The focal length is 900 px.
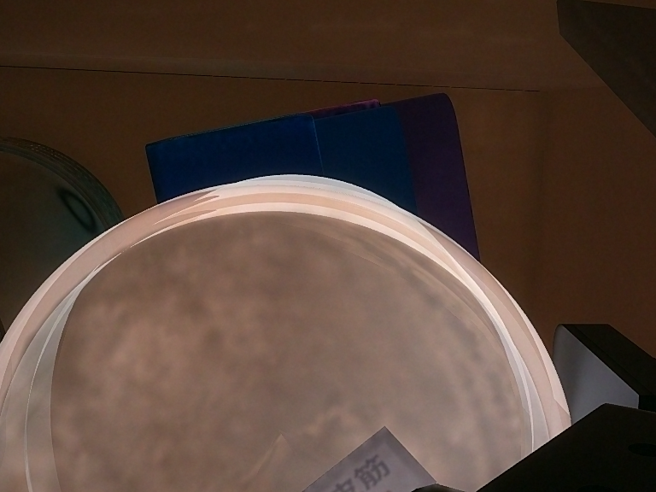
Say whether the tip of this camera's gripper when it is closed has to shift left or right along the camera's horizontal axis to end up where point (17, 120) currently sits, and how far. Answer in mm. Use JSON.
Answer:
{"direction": "left", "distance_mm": 77}

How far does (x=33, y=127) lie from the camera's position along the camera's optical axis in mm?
248

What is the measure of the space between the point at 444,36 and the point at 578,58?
2.3 centimetres

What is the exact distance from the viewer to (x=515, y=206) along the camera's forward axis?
26.4 cm

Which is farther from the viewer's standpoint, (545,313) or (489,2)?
(545,313)

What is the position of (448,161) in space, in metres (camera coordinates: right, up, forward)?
(0.030, 0.021, 0.226)

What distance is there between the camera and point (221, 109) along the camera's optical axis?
0.826ft

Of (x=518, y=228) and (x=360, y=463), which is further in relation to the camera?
(x=518, y=228)

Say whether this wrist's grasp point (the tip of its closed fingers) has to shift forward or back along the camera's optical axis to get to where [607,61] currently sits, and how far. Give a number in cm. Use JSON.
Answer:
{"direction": "back", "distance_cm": 10.5}

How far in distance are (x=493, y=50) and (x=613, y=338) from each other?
52mm

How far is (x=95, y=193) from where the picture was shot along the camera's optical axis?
9.17 inches

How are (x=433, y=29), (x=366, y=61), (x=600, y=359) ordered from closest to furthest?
(x=600, y=359) → (x=433, y=29) → (x=366, y=61)

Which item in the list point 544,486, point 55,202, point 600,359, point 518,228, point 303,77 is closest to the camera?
point 544,486

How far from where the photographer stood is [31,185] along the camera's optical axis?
0.671 feet

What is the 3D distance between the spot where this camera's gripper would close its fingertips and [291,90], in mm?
135

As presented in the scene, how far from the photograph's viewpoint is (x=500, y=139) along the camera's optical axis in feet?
0.85

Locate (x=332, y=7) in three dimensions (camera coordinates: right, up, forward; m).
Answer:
(0.001, 0.033, 0.125)

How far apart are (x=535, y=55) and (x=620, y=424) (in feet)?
0.30

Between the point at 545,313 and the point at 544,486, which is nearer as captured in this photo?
the point at 544,486

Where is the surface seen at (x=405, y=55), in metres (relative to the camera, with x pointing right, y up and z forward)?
(0.014, 0.034, 0.160)

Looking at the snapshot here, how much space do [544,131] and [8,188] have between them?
0.489 ft

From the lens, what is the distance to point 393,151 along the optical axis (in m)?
0.19

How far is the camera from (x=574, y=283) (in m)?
0.23

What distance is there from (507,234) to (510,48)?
13.0 centimetres

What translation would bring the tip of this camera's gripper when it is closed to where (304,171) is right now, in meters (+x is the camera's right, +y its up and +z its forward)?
(0.002, 0.036, 0.055)

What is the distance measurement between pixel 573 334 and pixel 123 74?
6.57 inches

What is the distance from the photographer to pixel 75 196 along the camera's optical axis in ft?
0.73
